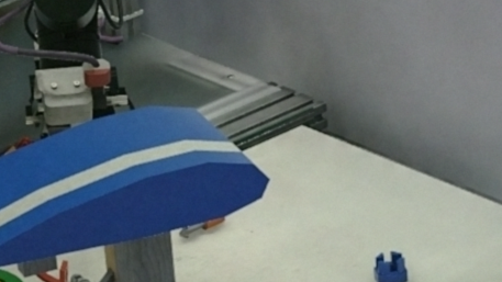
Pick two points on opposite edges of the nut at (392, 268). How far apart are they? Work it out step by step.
Real size: about 3.1 cm
Opposite edges: (373, 271), (406, 267)
Size in pixels = sqrt((406 - 373)^2 + (271 - 267)^2) = 33 px
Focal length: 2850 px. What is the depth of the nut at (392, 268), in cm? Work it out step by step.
Distance = focal length * real size / size in pixels = 2850 * 3.1 / 33 = 267.7 cm
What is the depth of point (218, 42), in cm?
318.5
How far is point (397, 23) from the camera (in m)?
2.938
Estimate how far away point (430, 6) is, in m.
2.888
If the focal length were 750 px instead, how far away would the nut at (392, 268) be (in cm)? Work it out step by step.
Distance = focal length * real size / size in pixels = 750 * 3.1 / 33 = 70.5 cm
